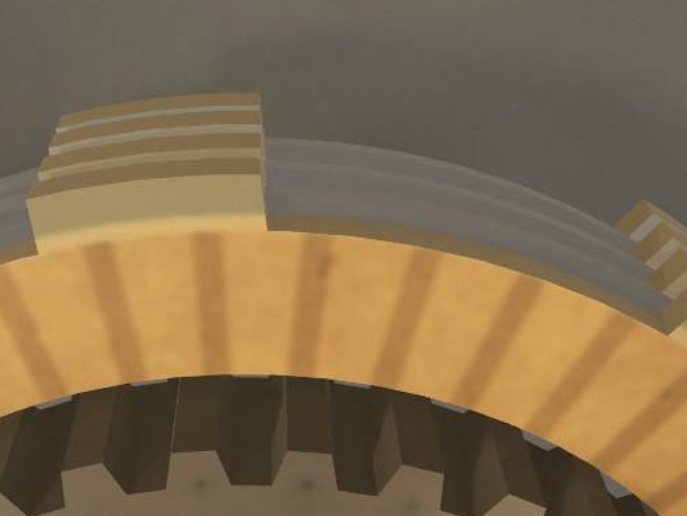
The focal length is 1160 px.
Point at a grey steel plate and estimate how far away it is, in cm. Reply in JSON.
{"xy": [540, 247], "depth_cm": 8.1}
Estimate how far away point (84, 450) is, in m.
0.081
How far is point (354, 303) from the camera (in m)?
0.080
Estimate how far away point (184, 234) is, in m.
0.078
